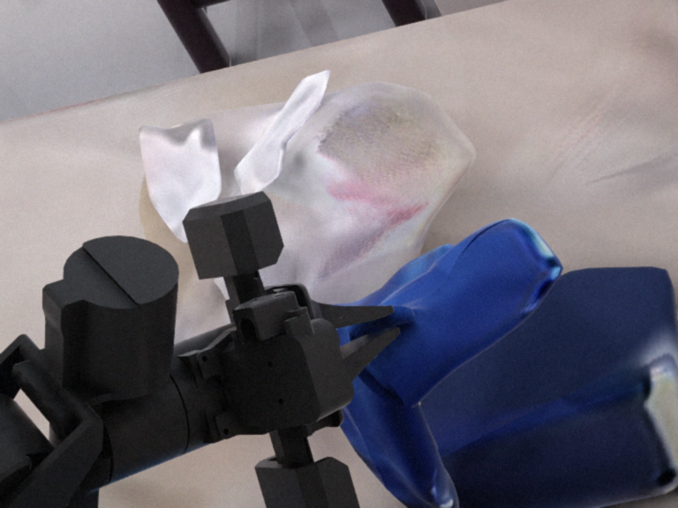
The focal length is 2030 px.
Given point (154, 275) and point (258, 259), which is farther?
point (258, 259)

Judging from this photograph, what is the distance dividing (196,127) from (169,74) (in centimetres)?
89.7

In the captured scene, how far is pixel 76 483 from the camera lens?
1.009m

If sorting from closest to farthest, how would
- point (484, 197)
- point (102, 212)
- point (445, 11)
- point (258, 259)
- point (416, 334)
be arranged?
1. point (258, 259)
2. point (416, 334)
3. point (484, 197)
4. point (102, 212)
5. point (445, 11)

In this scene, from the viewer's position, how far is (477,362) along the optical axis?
1.350m

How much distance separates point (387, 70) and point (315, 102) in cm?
24.1

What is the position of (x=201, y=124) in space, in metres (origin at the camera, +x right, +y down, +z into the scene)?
(-0.093, -0.088, 1.381)

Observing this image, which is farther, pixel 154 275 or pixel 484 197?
pixel 484 197

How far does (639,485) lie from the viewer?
50.25 inches

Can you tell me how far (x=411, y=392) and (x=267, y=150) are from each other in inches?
10.16

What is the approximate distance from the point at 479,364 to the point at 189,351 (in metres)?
0.328

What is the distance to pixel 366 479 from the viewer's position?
137.3 centimetres

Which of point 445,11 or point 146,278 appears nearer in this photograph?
point 146,278

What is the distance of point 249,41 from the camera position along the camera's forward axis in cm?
225.2

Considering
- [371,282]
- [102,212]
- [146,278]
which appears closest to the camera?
[146,278]

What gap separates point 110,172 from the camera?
1.607m

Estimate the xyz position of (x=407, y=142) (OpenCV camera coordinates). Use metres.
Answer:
(0.046, -0.075, 1.370)

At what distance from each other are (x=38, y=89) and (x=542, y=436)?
1.170 meters

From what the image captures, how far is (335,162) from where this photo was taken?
1352 millimetres

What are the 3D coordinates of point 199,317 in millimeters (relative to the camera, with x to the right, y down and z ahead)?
(-95, 43, 1395)

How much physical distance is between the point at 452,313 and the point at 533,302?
0.051 m

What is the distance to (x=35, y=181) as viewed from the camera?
1.631 meters

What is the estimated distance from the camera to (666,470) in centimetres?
127.1
